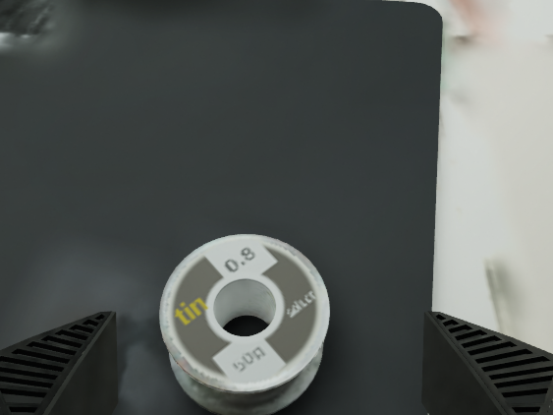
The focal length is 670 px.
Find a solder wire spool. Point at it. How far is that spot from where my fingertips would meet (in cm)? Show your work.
Where the fingertips would meet: pixel (269, 338), depth ≈ 20.5 cm
Solder wire spool: pixel (301, 303), depth ≈ 22.4 cm
Ahead = object depth - fingertip depth = 22.4 - 20.5 = 1.9 cm
Right of the fingertips ≈ 1.1 cm
Down from the fingertips ≈ -0.8 cm
Straight-line distance = √(ahead² + right² + down²) = √(1.9² + 1.1² + (-0.8)²) = 2.3 cm
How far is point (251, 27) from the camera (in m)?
0.35
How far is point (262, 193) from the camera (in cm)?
28.7
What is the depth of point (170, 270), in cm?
26.4
